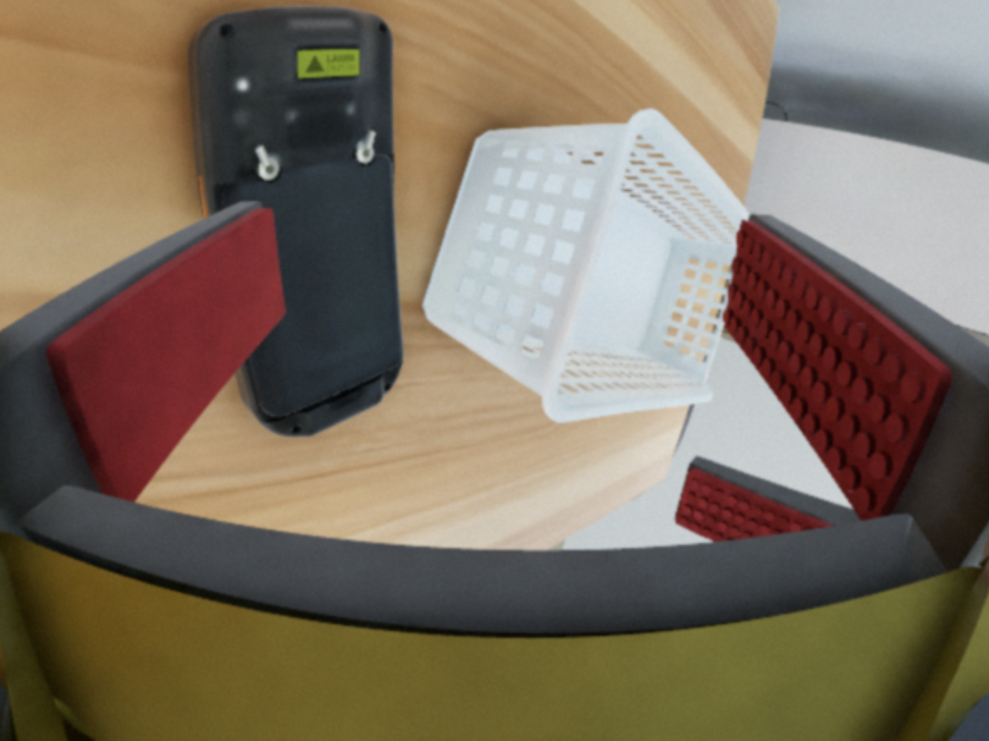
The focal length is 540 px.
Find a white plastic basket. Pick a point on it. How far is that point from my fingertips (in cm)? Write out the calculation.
Where the fingertips would meet: at (503, 243), depth ≈ 10.8 cm
White plastic basket: at (527, 230), depth ≈ 21.5 cm
Forward = object depth − fingertip depth = 21.5 − 10.8 = 10.7 cm
Right of the fingertips ≈ 0.4 cm
Down from the fingertips ≈ -1.5 cm
Straight-line distance = √(forward² + right² + down²) = √(10.7² + 0.4² + (-1.5)²) = 10.8 cm
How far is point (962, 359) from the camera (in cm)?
4.2
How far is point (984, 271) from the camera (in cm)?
48.8
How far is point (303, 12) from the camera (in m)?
0.14
